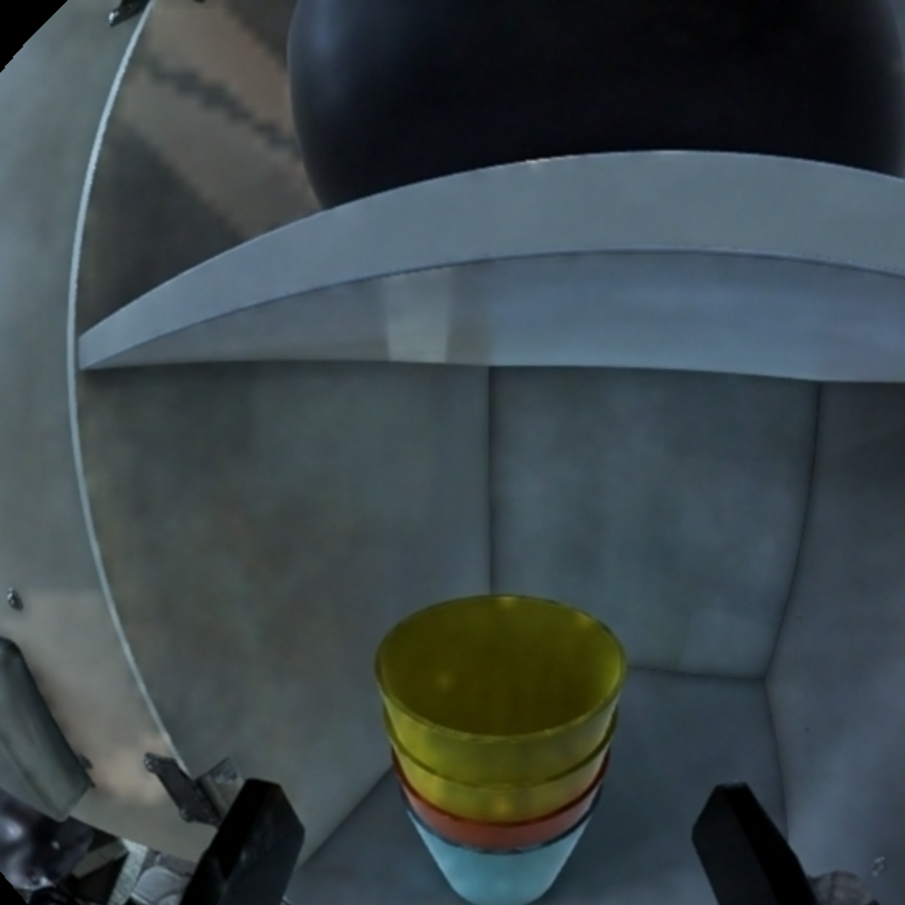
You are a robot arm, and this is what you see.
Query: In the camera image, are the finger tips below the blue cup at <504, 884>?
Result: No.
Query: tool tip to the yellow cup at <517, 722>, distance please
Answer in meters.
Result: The distance from the fingertips to the yellow cup at <517, 722> is 0.096 meters.
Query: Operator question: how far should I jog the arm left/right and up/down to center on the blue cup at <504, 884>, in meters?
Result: The planar move that aligns the end effector with the blue cup at <504, 884> is 0.002 meters right and 0.093 meters down.
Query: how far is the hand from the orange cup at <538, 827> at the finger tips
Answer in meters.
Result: From the fingertips, the distance to the orange cup at <538, 827> comes to 0.046 meters.
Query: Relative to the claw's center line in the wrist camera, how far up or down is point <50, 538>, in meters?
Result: According to the wrist camera, point <50, 538> sits relative to the claw's center line at 0.043 meters up.
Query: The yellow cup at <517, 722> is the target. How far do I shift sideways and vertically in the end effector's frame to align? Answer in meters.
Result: In the end effector's frame, pointing the fingers straight at the yellow cup at <517, 722> calls for a shift of 0.007 meters right and 0.057 meters down.
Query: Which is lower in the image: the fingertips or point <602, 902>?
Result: In the image, point <602, 902> appears lower than the fingertips.
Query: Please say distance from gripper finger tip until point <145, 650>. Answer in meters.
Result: From the fingertips, the distance to point <145, 650> comes to 0.109 meters.
